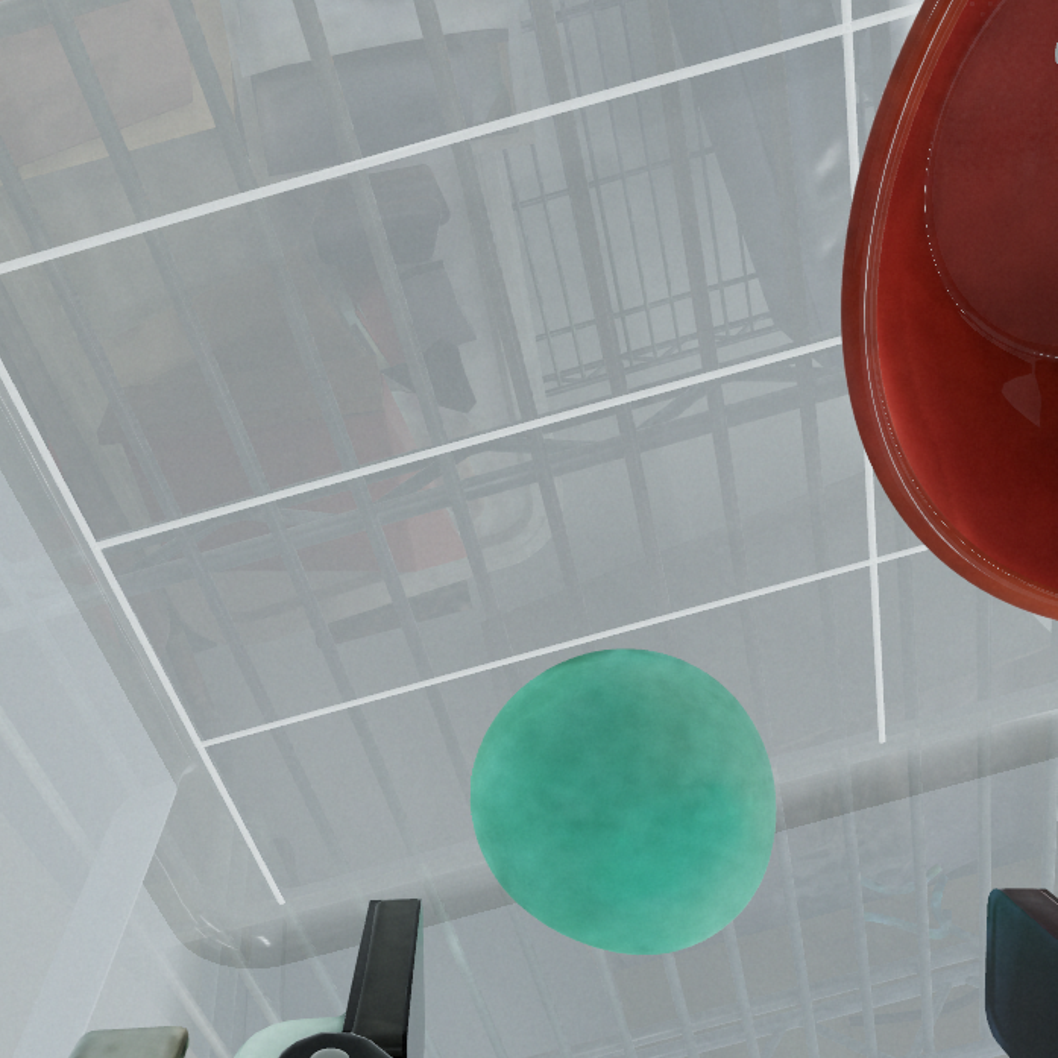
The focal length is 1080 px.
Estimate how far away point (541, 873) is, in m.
0.22
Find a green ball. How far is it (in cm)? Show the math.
Location: (670, 793)
Edges: (470, 801), (775, 801)
Apparent span = 775 − 470 = 305 px
Real span ≈ 6.4 cm
Depth = focal length × real span ÷ apparent span = 1080 × 6.4 ÷ 305 = 22.7 cm
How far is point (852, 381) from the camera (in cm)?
17.0
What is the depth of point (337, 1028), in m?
0.12
